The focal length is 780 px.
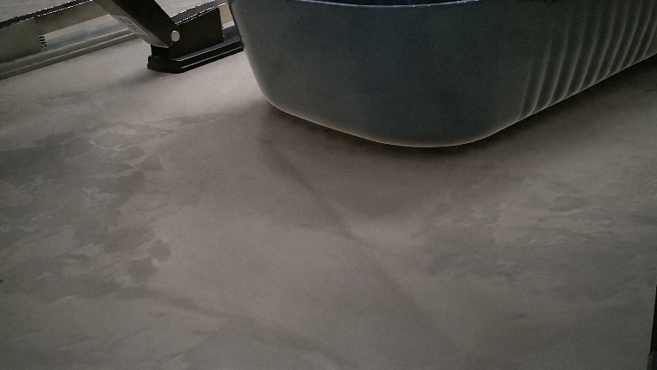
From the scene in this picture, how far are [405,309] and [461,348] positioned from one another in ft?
0.08

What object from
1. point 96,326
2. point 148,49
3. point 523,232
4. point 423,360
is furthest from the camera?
point 148,49

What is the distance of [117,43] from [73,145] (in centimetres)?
19.5

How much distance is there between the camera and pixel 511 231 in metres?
0.27

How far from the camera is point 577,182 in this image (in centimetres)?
29.9

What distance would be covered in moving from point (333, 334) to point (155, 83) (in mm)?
280

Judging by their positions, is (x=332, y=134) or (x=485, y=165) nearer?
(x=485, y=165)

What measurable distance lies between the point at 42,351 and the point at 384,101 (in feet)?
0.53

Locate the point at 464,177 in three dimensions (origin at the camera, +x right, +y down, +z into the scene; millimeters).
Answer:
(54, -3, 310)

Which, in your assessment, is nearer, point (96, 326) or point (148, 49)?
point (96, 326)

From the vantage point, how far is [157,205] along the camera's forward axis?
31.1 cm

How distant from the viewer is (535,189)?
0.30 m

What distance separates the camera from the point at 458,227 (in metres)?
0.28

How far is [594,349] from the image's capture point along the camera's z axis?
0.21 m

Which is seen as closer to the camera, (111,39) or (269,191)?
(269,191)

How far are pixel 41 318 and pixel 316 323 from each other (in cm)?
8.9

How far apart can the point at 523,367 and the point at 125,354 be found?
0.11 meters

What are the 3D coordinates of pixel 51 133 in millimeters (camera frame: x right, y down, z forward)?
(-143, -27, 399)

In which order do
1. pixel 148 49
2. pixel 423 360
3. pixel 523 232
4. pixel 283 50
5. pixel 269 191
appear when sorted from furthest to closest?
pixel 148 49
pixel 283 50
pixel 269 191
pixel 523 232
pixel 423 360

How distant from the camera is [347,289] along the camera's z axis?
0.24 meters

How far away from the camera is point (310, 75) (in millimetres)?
343

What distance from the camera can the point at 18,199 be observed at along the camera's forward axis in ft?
1.08

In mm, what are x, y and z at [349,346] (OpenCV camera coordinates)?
(6, 46, 219)
